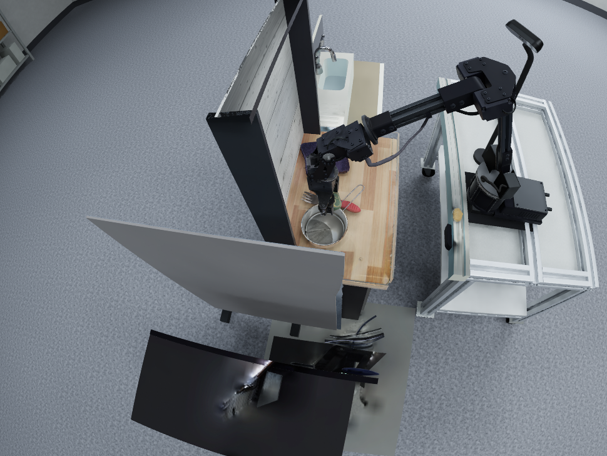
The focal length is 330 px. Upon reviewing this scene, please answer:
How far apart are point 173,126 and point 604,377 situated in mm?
2391

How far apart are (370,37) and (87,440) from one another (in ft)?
8.623

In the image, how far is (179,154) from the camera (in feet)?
4.992

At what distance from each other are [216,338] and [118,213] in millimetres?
800

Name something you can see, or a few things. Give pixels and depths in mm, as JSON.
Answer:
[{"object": "metal pan", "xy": [327, 225], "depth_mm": 700}]

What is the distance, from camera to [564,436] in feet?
2.552

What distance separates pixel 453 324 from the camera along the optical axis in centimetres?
104.7

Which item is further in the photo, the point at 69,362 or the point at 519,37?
the point at 69,362

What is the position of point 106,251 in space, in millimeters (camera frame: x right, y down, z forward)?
(-915, 106, 1325)

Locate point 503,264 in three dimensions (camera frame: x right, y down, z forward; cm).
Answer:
(43.5, 7.9, 61.8)

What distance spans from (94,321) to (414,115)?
1418 millimetres

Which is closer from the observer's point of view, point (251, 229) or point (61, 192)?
point (251, 229)

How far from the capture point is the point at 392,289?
113.1cm

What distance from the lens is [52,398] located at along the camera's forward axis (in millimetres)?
1030

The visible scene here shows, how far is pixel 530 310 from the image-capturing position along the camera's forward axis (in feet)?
2.741

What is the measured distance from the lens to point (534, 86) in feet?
5.050

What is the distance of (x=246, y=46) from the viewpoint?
189.1 centimetres

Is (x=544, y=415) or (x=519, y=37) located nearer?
(x=519, y=37)
